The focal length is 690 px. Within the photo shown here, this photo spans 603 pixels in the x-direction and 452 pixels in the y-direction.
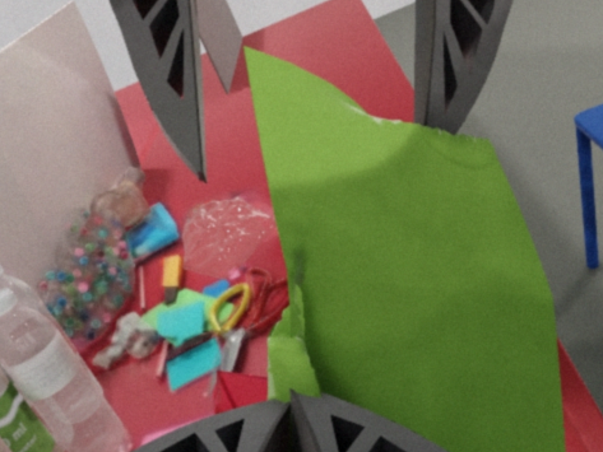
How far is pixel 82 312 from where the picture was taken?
1018 mm

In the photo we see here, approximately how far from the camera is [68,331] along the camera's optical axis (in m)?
0.957

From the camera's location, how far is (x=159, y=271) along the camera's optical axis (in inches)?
43.89

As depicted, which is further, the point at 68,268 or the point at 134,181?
the point at 134,181

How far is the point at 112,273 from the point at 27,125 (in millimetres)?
270

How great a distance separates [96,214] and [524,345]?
1175 millimetres

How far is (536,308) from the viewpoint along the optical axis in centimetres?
16.4

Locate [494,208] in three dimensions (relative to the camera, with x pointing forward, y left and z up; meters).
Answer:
(0.173, -0.048, 0.004)

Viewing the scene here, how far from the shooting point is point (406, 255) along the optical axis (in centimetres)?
14.9

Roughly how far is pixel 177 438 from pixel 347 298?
0.166ft

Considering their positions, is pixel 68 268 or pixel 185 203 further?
pixel 185 203

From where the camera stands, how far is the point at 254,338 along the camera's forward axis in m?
0.849

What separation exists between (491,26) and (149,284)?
962mm

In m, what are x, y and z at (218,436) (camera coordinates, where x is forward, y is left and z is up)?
(0.102, 0.012, -0.030)

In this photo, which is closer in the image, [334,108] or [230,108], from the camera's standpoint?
[334,108]

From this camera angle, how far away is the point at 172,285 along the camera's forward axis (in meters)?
1.029

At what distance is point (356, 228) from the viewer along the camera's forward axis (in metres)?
0.144

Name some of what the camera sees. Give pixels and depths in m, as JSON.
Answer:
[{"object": "green sheet", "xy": [366, 269], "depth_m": 0.141}, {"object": "crumpled grey scraps", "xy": [125, 322], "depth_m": 0.991}, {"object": "colored beads", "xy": [98, 266], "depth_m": 1.099}, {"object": "clear wrap", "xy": [225, 223], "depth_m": 1.126}]
